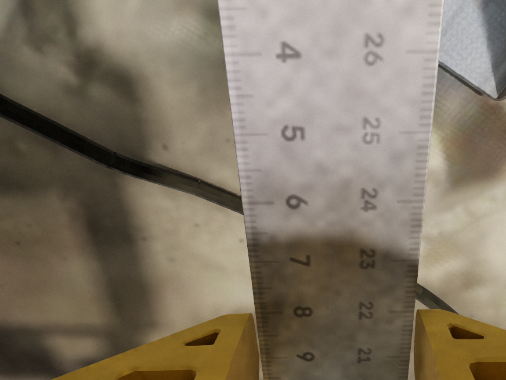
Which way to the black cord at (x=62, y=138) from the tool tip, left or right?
Left
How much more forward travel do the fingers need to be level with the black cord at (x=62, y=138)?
9.0 cm
